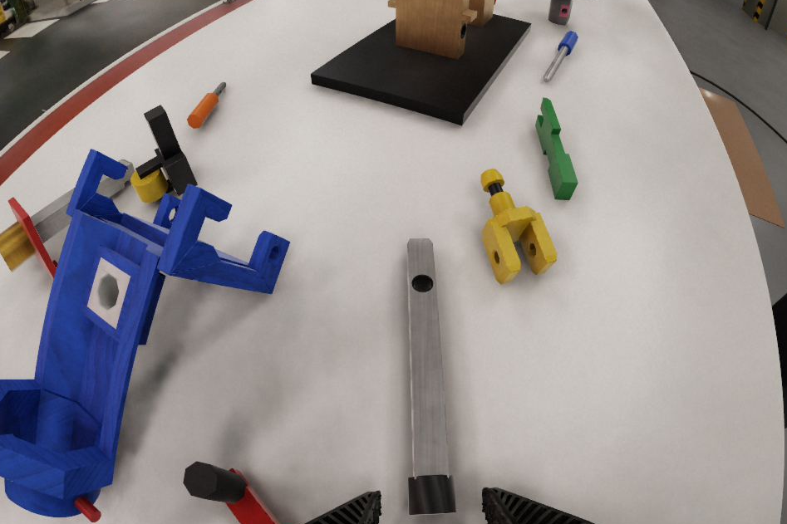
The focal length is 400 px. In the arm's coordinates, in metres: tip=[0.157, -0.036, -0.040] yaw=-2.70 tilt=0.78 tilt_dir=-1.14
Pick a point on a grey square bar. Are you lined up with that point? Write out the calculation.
Grey square bar: at (430, 433)
Spot straight below the gripper: (429, 496)
Offset right in the image ≈ 0.000 m
Offset up in the image ≈ 0.022 m
Image right, in the arm's axes = (cos(yaw), sin(yaw)) = (cos(-2.70), sin(-2.70)) = (-0.904, -0.427)
Image up, in the arm's axes = (-sin(yaw), cos(yaw)) = (0.427, -0.904)
Move = offset right * image right + offset up * image up = 0.000 * (-0.904, -0.427) + 0.022 * (0.427, -0.904) = (0.009, -0.020) m
Goal = tip + move = (0.157, -0.036) + (0.009, -0.020) = (0.166, -0.056) m
Distance to move = sqrt(0.009^2 + (-0.020)^2) = 0.022 m
Lined up (within 0.02 m)? 0.022 >= 0.02, so no
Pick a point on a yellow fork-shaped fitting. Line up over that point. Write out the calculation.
Yellow fork-shaped fitting: at (507, 232)
Spot straight below the gripper: (429, 496)
Offset right in the image ≈ 0.039 m
Offset up in the image ≈ 0.110 m
Image right, in the arm's axes = (cos(yaw), sin(yaw)) = (cos(-2.70), sin(-2.70)) = (-0.904, -0.427)
Image up, in the arm's axes = (-sin(yaw), cos(yaw)) = (0.427, -0.904)
Move = offset right * image right + offset up * image up = 0.039 * (-0.904, -0.427) + 0.110 * (0.427, -0.904) = (0.012, -0.116) m
Goal = tip + move = (0.157, -0.036) + (0.012, -0.116) = (0.169, -0.152) m
Distance to move = sqrt(0.012^2 + (-0.116)^2) = 0.117 m
Lined up already (within 0.02 m)? 0.117 >= 0.02, so no
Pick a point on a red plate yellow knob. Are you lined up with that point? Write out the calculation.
Red plate yellow knob: at (36, 232)
Spot straight below the gripper: (429, 496)
Offset right in the image ≈ -0.211 m
Offset up in the image ≈ 0.092 m
Image right, in the arm's axes = (cos(yaw), sin(yaw)) = (cos(-2.70), sin(-2.70)) = (-0.904, -0.427)
Image up, in the arm's axes = (-sin(yaw), cos(yaw)) = (0.427, -0.904)
Move = offset right * image right + offset up * image up = -0.211 * (-0.904, -0.427) + 0.092 * (0.427, -0.904) = (0.230, 0.007) m
Goal = tip + move = (0.157, -0.036) + (0.230, 0.007) = (0.387, -0.029) m
Distance to move = sqrt(0.230^2 + 0.007^2) = 0.230 m
Lined up (within 0.02 m)? 0.230 >= 0.02, so no
